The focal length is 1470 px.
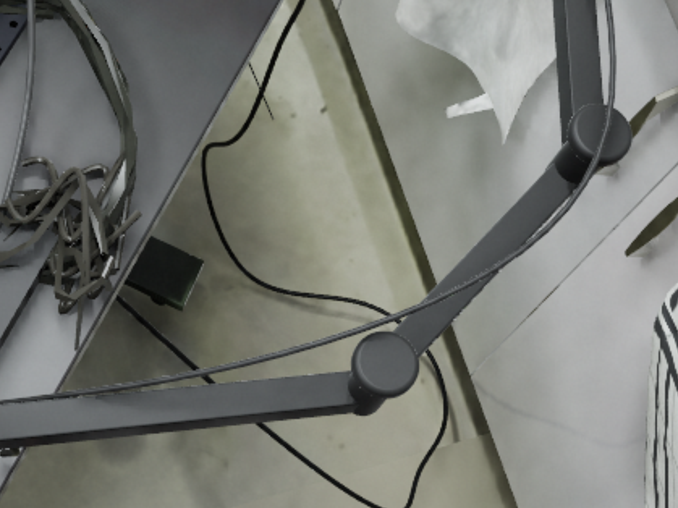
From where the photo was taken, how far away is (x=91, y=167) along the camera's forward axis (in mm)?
1104

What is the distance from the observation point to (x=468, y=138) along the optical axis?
170.4cm

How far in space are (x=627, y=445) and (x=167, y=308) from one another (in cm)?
69.6

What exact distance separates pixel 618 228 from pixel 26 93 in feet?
1.984

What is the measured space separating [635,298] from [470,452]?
23.41 inches

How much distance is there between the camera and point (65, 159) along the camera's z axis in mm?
1114

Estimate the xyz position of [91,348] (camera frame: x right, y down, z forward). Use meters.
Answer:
(-0.323, 0.123, 1.901)

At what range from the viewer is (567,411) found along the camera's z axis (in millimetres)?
1619

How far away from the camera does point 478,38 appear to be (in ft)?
5.216

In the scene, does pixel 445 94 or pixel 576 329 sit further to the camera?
pixel 445 94

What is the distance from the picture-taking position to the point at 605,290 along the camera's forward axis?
1.464 m

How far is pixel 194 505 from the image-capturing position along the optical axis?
72.96 inches

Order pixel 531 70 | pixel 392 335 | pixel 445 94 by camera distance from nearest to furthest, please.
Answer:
pixel 392 335 → pixel 531 70 → pixel 445 94

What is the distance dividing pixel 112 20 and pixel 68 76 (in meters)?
0.062

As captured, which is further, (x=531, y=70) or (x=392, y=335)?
(x=531, y=70)

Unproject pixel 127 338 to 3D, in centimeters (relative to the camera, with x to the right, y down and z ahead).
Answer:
(-27.8, 11.1, 191.5)

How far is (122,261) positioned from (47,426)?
267 millimetres

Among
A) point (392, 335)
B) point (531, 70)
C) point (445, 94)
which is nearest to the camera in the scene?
point (392, 335)

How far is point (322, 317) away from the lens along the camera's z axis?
1980 mm

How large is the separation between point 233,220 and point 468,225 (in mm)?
384

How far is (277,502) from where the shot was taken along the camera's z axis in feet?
6.155

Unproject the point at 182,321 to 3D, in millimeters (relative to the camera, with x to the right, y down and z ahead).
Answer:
(-208, 89, 1939)

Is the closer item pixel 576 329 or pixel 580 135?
pixel 580 135
